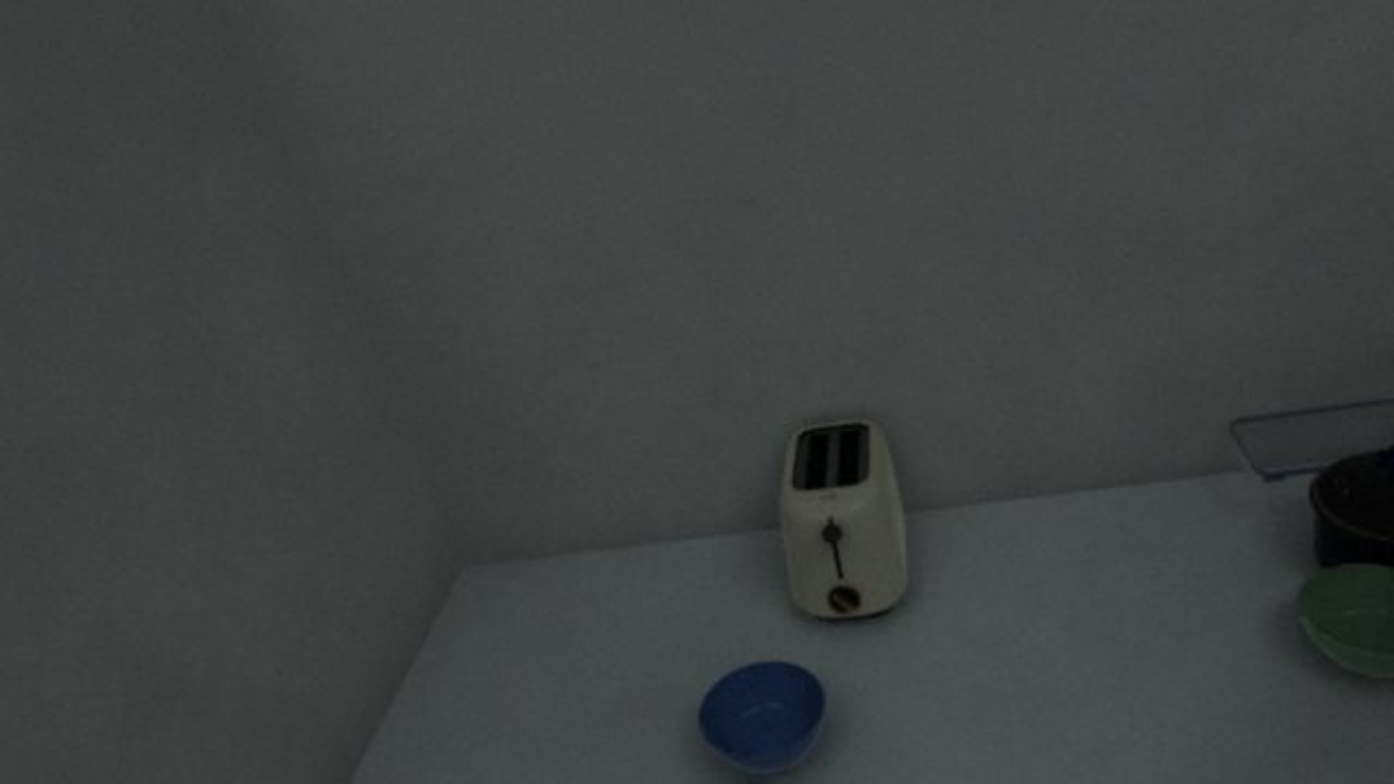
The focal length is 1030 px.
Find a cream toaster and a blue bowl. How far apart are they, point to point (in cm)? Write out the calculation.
Cream toaster: at (824, 517), depth ~ 111.6 cm
Blue bowl: at (774, 721), depth ~ 105.6 cm
Gap across the image ~ 21.2 cm
Depth gap = 111.6 - 105.6 = 6.0 cm
Straight-line distance = sqrt(gap across the image**2 + depth gap**2) = sqrt(21.2**2 + 6.0**2) = 22.0 cm
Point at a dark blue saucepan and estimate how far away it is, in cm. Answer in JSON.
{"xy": [1327, 541], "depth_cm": 103.3}
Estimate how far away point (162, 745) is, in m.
0.89
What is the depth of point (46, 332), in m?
0.83
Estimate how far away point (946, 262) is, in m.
1.17
